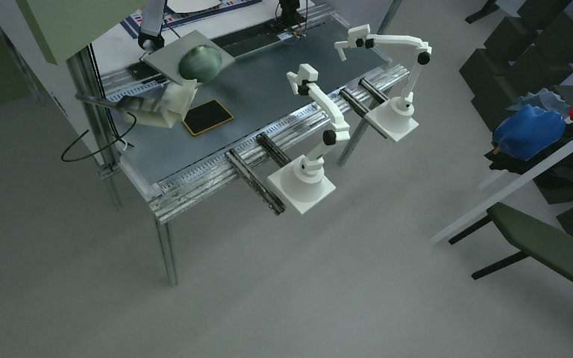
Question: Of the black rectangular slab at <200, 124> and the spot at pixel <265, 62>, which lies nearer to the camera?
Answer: the black rectangular slab at <200, 124>

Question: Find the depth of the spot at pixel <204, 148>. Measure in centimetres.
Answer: 106.8 centimeters

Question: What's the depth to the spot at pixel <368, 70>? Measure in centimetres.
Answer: 146.2 centimeters

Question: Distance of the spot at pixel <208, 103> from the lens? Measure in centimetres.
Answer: 115.8 centimeters

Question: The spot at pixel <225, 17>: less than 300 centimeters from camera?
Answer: yes

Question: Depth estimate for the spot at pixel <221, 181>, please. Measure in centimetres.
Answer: 103.1 centimeters

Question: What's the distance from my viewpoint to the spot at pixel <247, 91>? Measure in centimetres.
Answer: 124.0 centimeters

